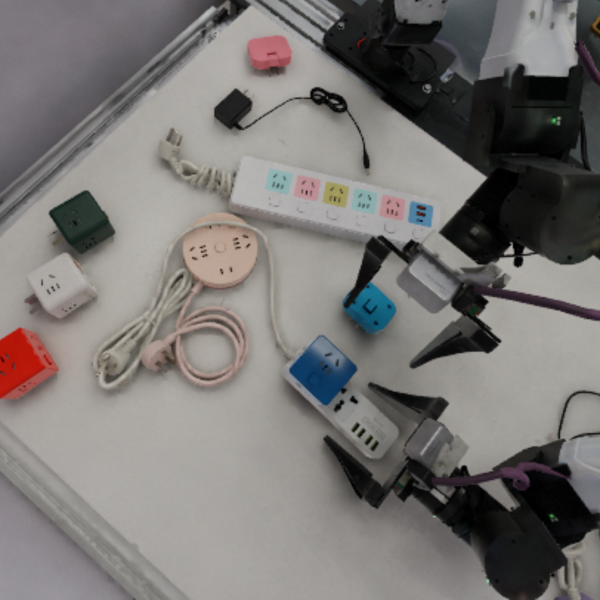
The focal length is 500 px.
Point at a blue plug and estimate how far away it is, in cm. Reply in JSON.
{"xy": [324, 361], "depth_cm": 57.7}
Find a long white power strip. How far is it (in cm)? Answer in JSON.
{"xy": [251, 185], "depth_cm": 70.2}
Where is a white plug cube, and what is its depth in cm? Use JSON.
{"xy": [73, 287], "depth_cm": 60.9}
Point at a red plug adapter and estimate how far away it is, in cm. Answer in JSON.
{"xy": [24, 359], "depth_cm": 57.7}
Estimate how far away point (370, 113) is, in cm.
79.2
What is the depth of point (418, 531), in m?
0.617
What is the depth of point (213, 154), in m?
0.745
